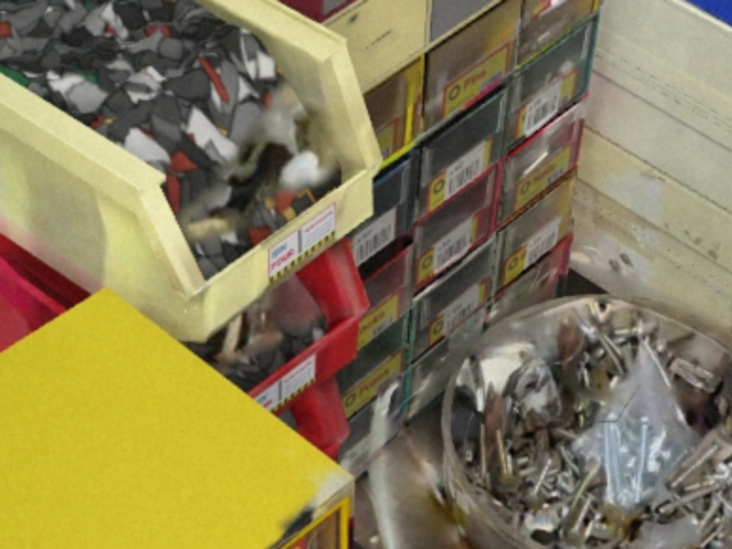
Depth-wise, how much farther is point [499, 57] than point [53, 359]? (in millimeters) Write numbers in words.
two hundred forty-six millimetres

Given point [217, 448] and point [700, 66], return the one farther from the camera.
point [700, 66]

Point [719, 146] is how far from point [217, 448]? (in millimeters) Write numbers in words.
four hundred eighty-six millimetres

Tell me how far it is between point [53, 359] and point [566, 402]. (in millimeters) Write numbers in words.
four hundred twenty-nine millimetres

